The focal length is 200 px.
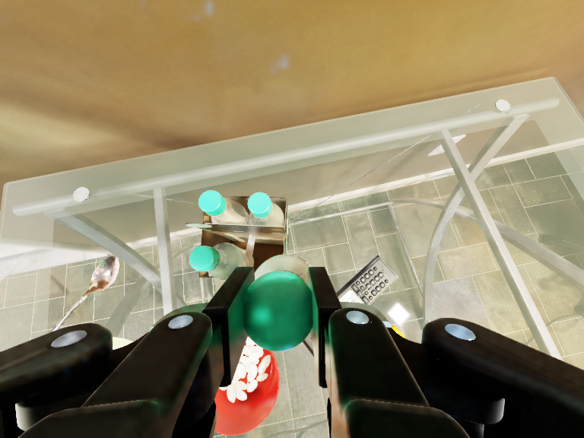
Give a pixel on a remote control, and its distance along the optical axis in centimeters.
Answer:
(366, 284), 33.2 centimeters

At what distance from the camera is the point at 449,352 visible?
35 mm

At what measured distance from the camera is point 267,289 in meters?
0.07

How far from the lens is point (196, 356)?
3.6 centimetres

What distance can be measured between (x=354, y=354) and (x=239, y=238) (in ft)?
1.03

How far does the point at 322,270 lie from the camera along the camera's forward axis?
8.1 cm

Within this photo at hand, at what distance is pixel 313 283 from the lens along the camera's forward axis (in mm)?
69

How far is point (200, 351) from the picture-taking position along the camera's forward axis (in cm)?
3.7

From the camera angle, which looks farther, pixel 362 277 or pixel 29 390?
pixel 362 277

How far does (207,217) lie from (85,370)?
0.868 ft

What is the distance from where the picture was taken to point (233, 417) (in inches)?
11.25

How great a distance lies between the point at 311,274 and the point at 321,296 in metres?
0.02

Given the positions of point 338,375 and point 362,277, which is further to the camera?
point 362,277

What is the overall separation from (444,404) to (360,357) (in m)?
0.02

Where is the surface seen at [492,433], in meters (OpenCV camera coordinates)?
(0.037, 0.040, 0.037)

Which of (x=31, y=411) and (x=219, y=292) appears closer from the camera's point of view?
(x=31, y=411)

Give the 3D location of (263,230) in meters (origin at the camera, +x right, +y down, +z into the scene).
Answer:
(-0.033, 0.013, 0.234)

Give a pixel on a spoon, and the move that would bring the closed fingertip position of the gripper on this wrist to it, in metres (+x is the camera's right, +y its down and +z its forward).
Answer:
(104, 281), offset (-0.329, 0.080, 0.269)

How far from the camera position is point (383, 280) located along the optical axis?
0.33 metres

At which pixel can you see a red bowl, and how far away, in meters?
[252,412], 0.289 meters
